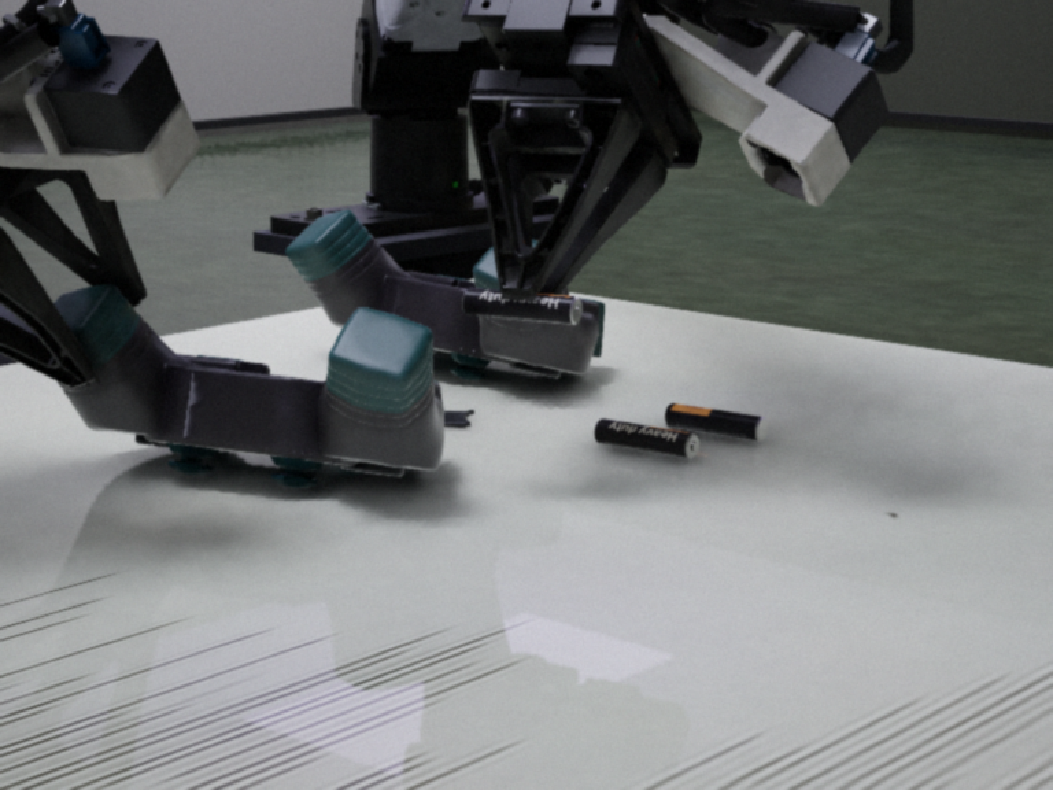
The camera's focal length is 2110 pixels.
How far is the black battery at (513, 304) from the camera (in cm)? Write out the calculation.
Actual span ≈ 4.5 cm
Opposite edges: (462, 300), (582, 311)
Apparent span = √((582 - 462)² + (311 - 300)²) = 121 px
Depth = focal length × actual span / apparent span = 2110 × 4.5 / 121 = 78.5 cm
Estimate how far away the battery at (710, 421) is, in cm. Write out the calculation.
Actual span ≈ 4.4 cm
Opposite edges: (664, 414), (767, 430)
Apparent span = √((767 - 664)² + (430 - 414)²) = 104 px
Depth = focal length × actual span / apparent span = 2110 × 4.4 / 104 = 89.3 cm
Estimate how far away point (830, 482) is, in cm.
78.7
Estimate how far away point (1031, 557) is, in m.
0.696
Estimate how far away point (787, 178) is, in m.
0.761
